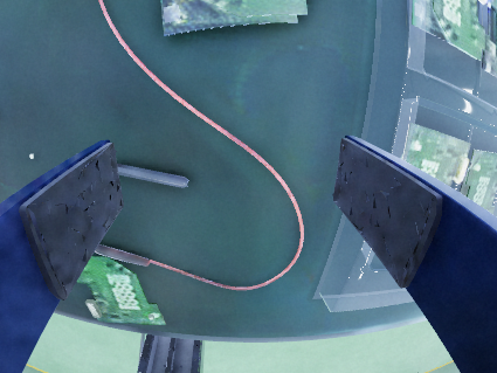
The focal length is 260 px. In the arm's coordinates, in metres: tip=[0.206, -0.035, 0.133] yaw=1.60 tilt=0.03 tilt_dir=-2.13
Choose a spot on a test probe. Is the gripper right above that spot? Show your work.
Test probe: pixel (139, 260)
Where the gripper would land: (227, 137)
Error right in the image ≈ -0.062 m
Error up in the image ≈ -0.081 m
Image right, in the arm's axes = (cos(yaw), sin(yaw)) = (cos(1.60), sin(1.60)) = (-0.029, 1.000)
Image up, in the arm's axes = (-sin(yaw), cos(yaw)) = (-1.000, -0.029)
Move = error right · image right + error up · image up = -0.062 · (-0.029, 1.000) + (-0.081) · (-1.000, -0.029) = (0.083, -0.060) m
Target = tip + move = (0.206, -0.035) + (0.083, -0.060) = (0.289, -0.095) m
Distance to move = √(0.083² + (-0.060)²) = 0.102 m
Lined up (within 0.02 m)? 0.102 ≥ 0.02, so no
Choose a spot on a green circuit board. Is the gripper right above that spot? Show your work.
Green circuit board: pixel (124, 298)
Where the gripper would land: (227, 137)
Error right in the image ≈ -0.088 m
Error up in the image ≈ -0.128 m
Image right, in the arm's axes = (cos(yaw), sin(yaw)) = (cos(1.60), sin(1.60)) = (-0.029, 1.000)
Image up, in the arm's axes = (-sin(yaw), cos(yaw)) = (-1.000, -0.029)
Move = error right · image right + error up · image up = -0.088 · (-0.029, 1.000) + (-0.128) · (-1.000, -0.029) = (0.131, -0.084) m
Target = tip + move = (0.206, -0.035) + (0.131, -0.084) = (0.337, -0.119) m
Distance to move = √(0.131² + (-0.084)²) = 0.156 m
Lined up (within 0.02 m)? 0.156 ≥ 0.02, so no
